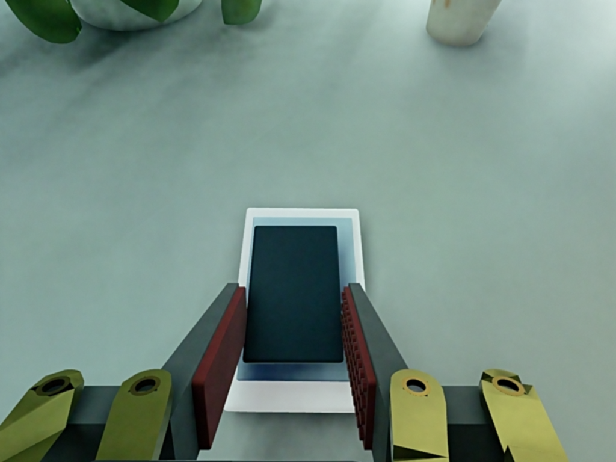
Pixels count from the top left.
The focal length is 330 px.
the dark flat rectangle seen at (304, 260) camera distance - 148 millimeters
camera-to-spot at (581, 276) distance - 198 millimeters
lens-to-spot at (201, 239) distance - 208 millimeters
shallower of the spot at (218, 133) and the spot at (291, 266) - the spot at (291, 266)
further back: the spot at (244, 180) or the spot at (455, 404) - the spot at (244, 180)
